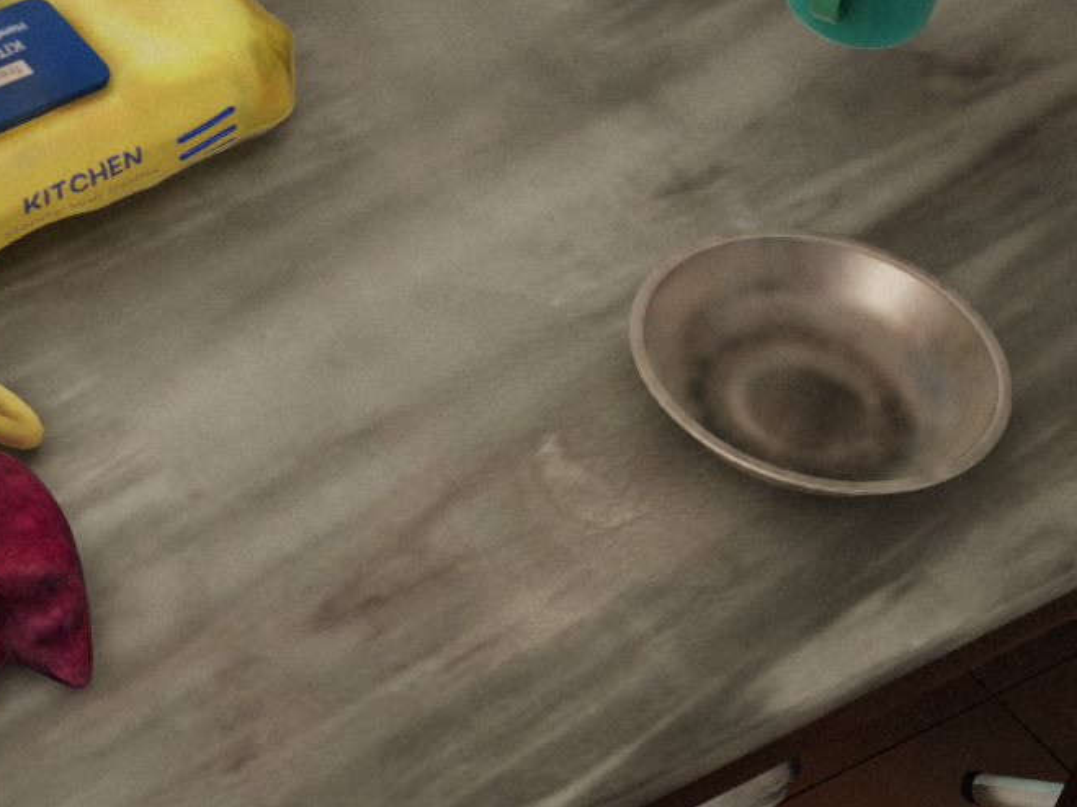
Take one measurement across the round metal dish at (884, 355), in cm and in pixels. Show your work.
True size ≈ 16.8 cm
Edge pixels: (634, 301), (1006, 425)
Size in the image = √((1006 − 634)² + (425 − 301)²) = 392 px
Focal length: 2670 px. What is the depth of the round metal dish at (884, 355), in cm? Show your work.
Distance from the camera = focal length × true size / size in the image = 2670 × 16.8 / 392 = 114.4 cm
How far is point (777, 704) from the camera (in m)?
1.066
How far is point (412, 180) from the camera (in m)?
1.286
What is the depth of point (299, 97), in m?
1.326
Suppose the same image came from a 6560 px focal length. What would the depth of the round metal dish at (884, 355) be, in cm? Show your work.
Distance from the camera = focal length × true size / size in the image = 6560 × 16.8 / 392 = 281.1 cm
